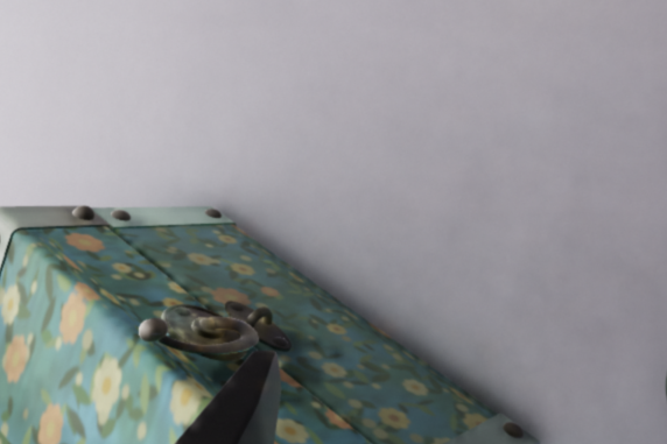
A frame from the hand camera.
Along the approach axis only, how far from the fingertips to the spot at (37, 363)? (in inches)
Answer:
About 2.1 in
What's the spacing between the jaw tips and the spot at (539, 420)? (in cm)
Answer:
About 10.2 cm
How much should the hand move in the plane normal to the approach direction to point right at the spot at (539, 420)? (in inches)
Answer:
Right 0.9 in / down 3.2 in
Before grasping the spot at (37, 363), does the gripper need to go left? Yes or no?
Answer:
Yes
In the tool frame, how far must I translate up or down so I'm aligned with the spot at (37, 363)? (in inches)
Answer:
Down 2.2 in
